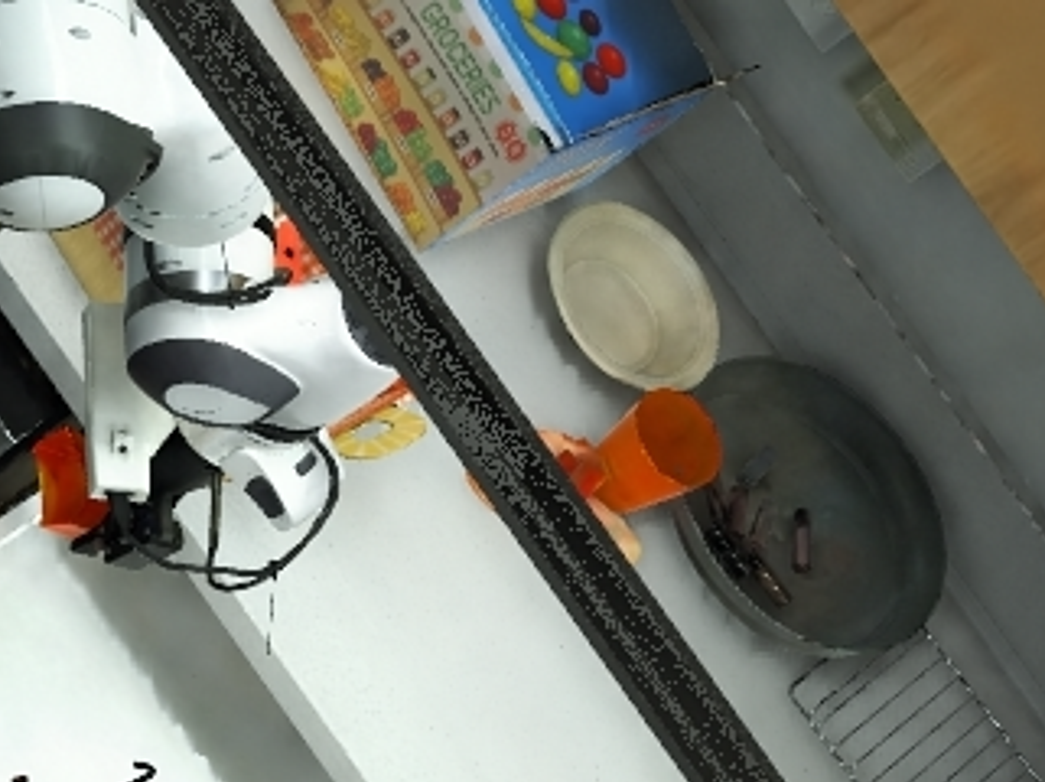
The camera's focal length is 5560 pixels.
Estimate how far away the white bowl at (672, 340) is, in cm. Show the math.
Actual size ≈ 15.7 cm
Opposite edges: (558, 225), (705, 372)
Size in the image = √((705 - 558)² + (372 - 225)²) = 208 px
Distance from the camera = focal length × actual size / size in the image = 5560 × 15.7 / 208 = 419.7 cm
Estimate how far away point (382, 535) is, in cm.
395.2
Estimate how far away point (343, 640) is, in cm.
389.2
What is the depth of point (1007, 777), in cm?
420.6
